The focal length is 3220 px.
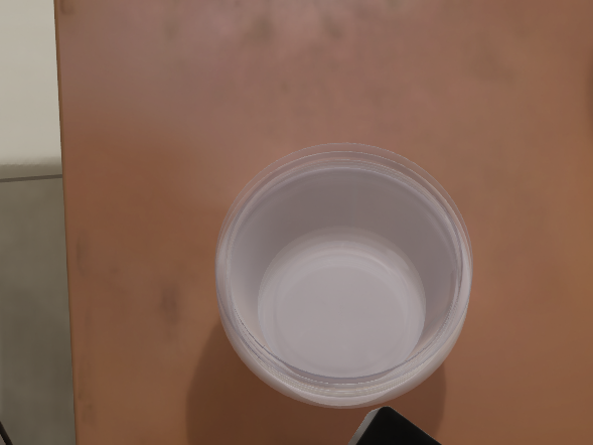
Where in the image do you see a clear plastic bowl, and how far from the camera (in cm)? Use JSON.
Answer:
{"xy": [378, 229], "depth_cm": 152.6}

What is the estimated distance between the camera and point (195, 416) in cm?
153.8

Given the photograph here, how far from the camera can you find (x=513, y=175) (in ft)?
5.179

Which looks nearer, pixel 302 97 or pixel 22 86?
pixel 302 97

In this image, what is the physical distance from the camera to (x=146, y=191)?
5.169ft

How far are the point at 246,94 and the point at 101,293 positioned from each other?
0.125 m

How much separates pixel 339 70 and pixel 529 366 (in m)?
0.178

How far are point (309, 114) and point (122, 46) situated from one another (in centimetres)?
10.0

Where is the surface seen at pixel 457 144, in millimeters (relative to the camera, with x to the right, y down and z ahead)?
(79, -38, 1584)

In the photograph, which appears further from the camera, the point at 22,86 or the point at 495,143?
the point at 22,86

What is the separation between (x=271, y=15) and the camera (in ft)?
5.270

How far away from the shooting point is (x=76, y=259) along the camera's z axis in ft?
5.131

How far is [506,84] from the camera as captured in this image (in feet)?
5.232

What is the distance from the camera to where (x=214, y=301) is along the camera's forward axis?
1557mm

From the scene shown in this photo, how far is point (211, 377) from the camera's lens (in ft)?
5.067

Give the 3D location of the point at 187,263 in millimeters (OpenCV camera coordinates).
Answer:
(-53, 20, 1563)

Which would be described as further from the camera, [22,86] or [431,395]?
[22,86]

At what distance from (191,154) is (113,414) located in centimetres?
13.7
